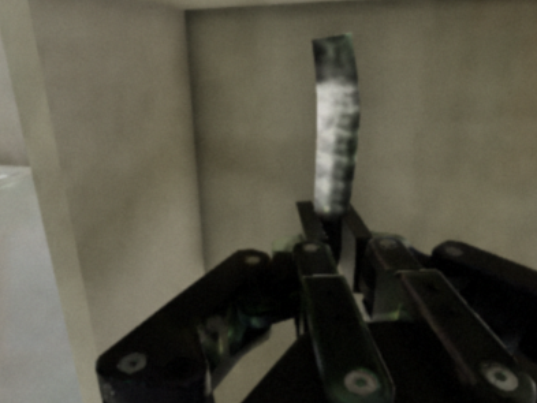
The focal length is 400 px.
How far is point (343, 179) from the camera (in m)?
0.148
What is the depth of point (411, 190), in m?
0.189
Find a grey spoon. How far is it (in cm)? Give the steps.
Pixel: (331, 107)
Edge pixels: (335, 35), (339, 259)
Size in pixels = sqrt((339 - 335)^2 + (259 - 35)^2) = 224 px
True size ≈ 8.2 cm
Depth = focal length * true size / size in pixels = 400 * 8.2 / 224 = 14.6 cm
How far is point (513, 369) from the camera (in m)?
0.073
